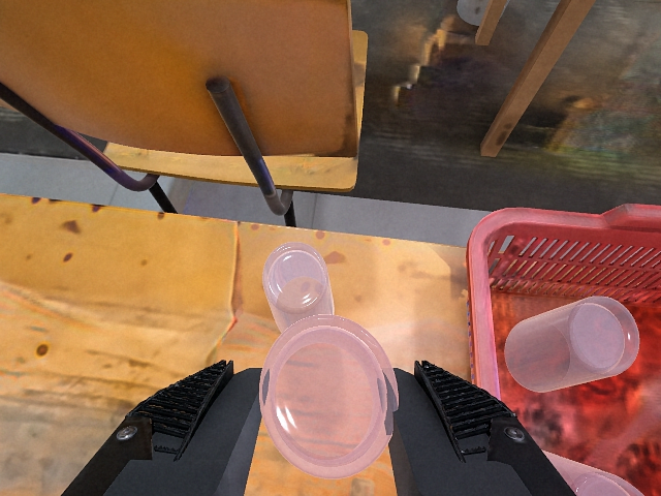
How far does the translucent cup seen at [356, 396] lie from the point of view of this shot? Answer in a sentence. -> The distance between the camera and the translucent cup seen at [356, 396] comes out to 13.0cm.
How far does the spot at [517, 221] lie from the point of view of this shot? Answer in a sentence. -> The distance between the camera and the spot at [517, 221] comes out to 26.3cm.
How far does the spot at [538, 219] lie from the point of view of this shot? Answer in a sentence. -> The distance between the camera and the spot at [538, 219] comes out to 26.3cm.
How far does the spot at [432, 371] lie from the point of view of this shot? Answer in a sentence. -> The distance between the camera and the spot at [432, 371] comes out to 14.6cm.
How far does the spot at [269, 160] lie from the point of view of this shot? Answer in a sentence. -> The distance between the camera and the spot at [269, 160] comes out to 61.1cm.
How far does the spot at [533, 413] lie from the point of view of this shot? Answer in a sentence. -> The distance between the camera and the spot at [533, 413] comes out to 30.6cm.
How long would a straight line from the translucent cup seen at [356, 396] to the spot at [517, 221] be? Answer in a sentence. -> Measured point to point, the translucent cup seen at [356, 396] and the spot at [517, 221] are 19.6cm apart.
What is the distance between the camera and the spot at [168, 73]? Answer in a sentence. -> Along the camera's viewing axis, the spot at [168, 73] is 27.9cm out.
